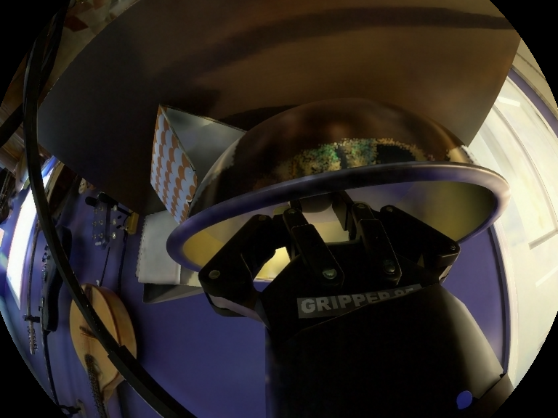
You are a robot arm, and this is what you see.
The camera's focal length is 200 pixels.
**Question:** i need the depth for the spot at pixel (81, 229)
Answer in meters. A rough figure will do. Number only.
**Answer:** 0.64

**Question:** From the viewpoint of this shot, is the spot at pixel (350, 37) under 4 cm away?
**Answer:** no

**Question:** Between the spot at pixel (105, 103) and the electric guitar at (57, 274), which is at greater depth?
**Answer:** electric guitar at (57, 274)

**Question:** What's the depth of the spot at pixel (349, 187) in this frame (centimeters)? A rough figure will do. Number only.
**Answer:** 4

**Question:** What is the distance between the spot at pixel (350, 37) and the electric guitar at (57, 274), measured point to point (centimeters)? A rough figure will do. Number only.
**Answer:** 93

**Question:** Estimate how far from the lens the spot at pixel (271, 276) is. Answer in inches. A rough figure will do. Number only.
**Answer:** 7

